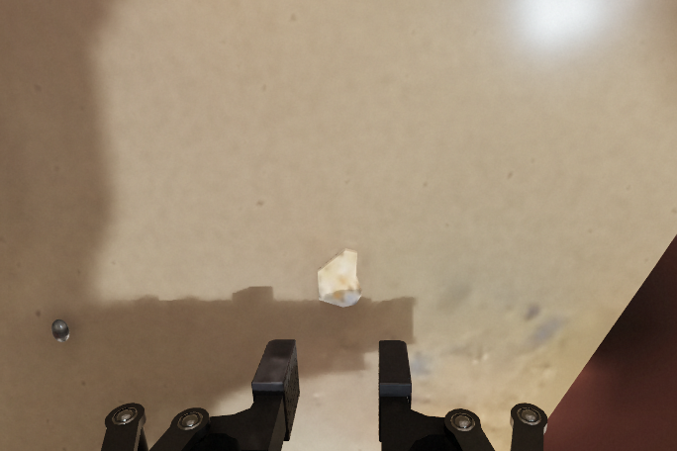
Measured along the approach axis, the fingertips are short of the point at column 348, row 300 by 0.038 metres.
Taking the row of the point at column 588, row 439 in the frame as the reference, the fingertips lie above it.
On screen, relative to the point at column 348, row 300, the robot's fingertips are lower.
